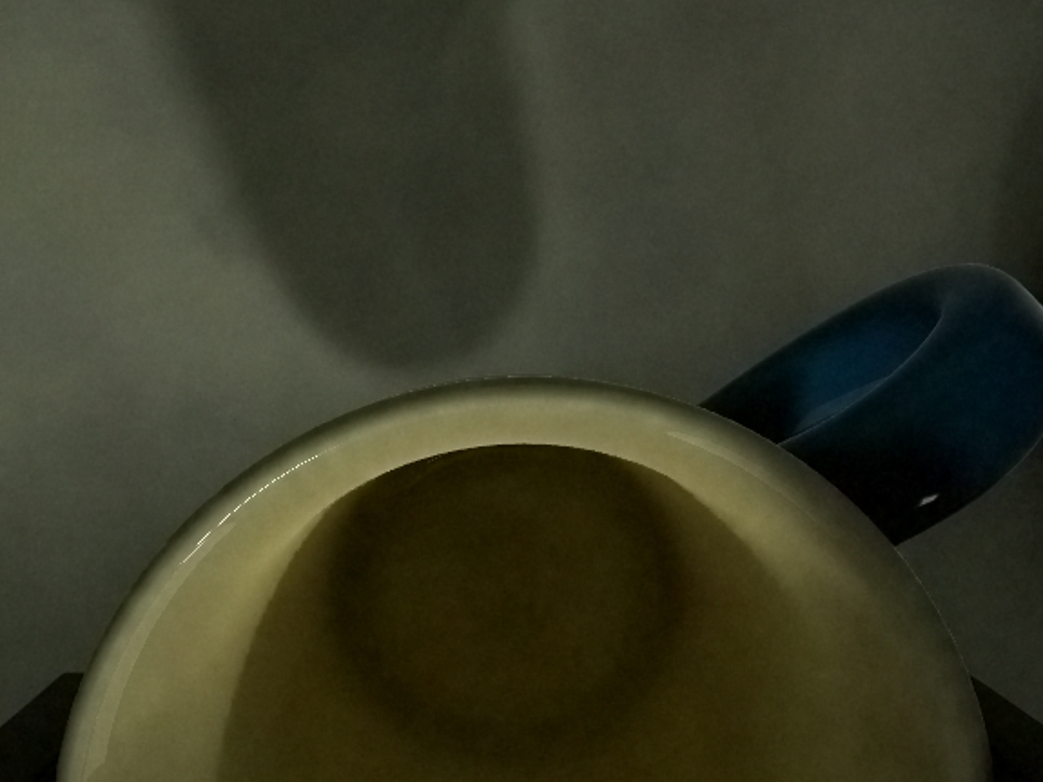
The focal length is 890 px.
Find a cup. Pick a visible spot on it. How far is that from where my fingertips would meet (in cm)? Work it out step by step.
Where the fingertips would meet: pixel (514, 766), depth ≈ 8.0 cm
Cup: pixel (610, 781), depth ≈ 10.7 cm
Forward = object depth − fingertip depth = 10.7 − 8.0 = 2.7 cm
Right of the fingertips ≈ 1.3 cm
Down from the fingertips ≈ 1.4 cm
Distance = √(forward² + right² + down²) = √(2.7² + 1.3² + 1.4²) = 3.3 cm
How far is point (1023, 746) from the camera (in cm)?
6.0
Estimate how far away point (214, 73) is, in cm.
16.5
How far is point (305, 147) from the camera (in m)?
0.17
